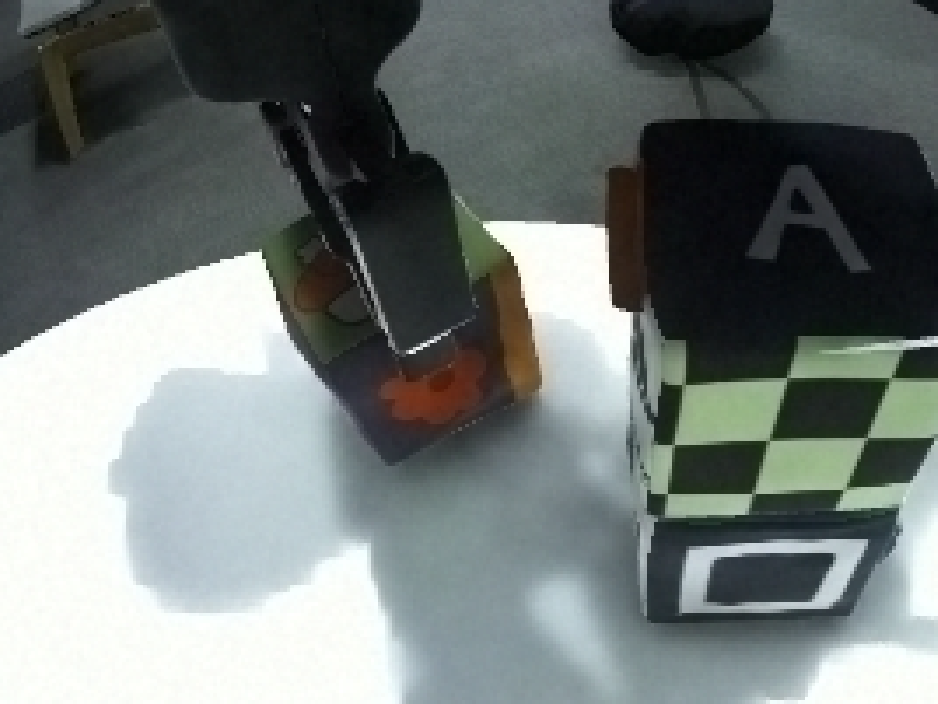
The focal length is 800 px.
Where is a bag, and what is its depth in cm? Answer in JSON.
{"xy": [659, 1], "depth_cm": 166.7}
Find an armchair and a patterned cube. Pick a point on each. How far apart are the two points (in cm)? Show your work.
Armchair: pixel (61, 15), depth ≈ 152.3 cm
Patterned cube: pixel (712, 579), depth ≈ 25.0 cm
Offset in the image plane ≈ 159.5 cm
Depth offset = 152.3 − 25.0 = 127.3 cm
Straight-line distance = √(offset in the image plane² + depth offset²) = √(159.5² + 127.3²) = 204.1 cm
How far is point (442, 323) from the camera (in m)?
0.23
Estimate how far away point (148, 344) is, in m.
0.38
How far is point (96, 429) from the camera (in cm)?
35.4
